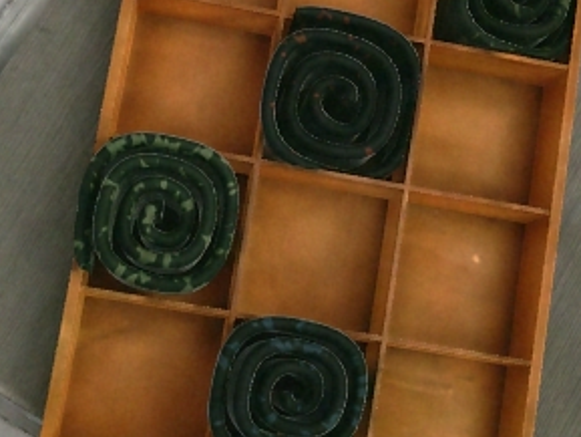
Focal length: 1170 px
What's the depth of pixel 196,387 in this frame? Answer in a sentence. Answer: The camera is 66.9 cm from pixel 196,387.
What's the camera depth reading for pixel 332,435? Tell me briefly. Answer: Somewhere near 62.3 cm.
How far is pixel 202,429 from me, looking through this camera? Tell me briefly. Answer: Around 66.6 cm.
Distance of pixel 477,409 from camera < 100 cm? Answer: Yes
